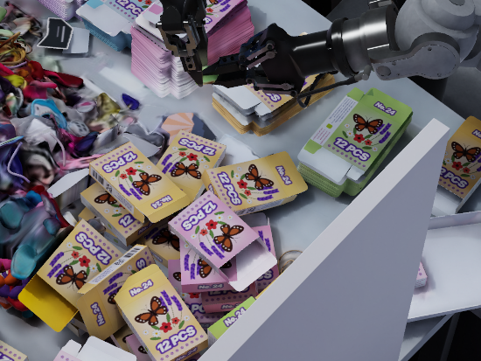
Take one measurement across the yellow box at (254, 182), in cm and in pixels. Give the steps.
Actual size: about 6.8 cm
Opposite edges: (249, 160), (260, 210)
Size in the image = sqrt((260 - 249)^2 + (210 - 160)^2) = 51 px
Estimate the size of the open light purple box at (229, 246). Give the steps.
Actual size: about 12.2 cm
Opposite edges: (186, 207), (261, 275)
Size in the image = sqrt((261 - 186)^2 + (275 - 207)^2) = 101 px
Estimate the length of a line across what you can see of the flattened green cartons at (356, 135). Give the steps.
Actual size: about 8.5 cm
Opposite edges: (329, 114), (379, 152)
Size in the image = sqrt((379 - 329)^2 + (152 - 114)^2) = 63 px
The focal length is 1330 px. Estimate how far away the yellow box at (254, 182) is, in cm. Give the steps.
Distance from the camera = focal length * actual size / size in the image = 1330 * 6.8 / 51 = 177.3 cm
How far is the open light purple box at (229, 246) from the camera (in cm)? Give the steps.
Distance from the camera = focal length * actual size / size in the image = 1330 * 12.2 / 101 = 160.7 cm
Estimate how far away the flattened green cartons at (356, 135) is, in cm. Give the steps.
Distance from the camera = focal length * actual size / size in the image = 1330 * 8.5 / 63 = 179.4 cm
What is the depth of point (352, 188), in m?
1.697
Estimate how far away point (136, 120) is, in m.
1.763
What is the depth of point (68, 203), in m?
1.683
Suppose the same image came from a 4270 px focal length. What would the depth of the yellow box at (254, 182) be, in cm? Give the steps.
Distance from the camera = focal length * actual size / size in the image = 4270 * 6.8 / 51 = 569.3 cm
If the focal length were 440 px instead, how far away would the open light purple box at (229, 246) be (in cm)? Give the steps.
Distance from the camera = focal length * actual size / size in the image = 440 * 12.2 / 101 = 53.1 cm
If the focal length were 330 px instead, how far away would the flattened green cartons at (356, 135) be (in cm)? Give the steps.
Distance from the camera = focal length * actual size / size in the image = 330 * 8.5 / 63 = 44.5 cm
